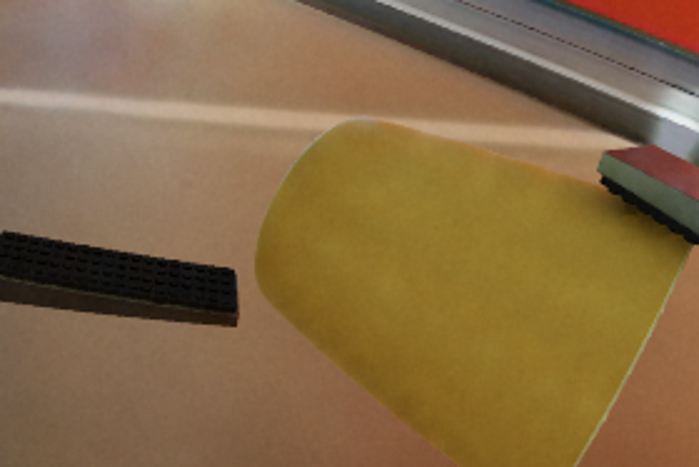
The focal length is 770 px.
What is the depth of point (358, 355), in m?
0.154
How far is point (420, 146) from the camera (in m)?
0.167
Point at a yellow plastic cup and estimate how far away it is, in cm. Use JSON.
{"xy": [483, 323], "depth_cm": 13.6}
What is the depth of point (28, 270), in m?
0.200
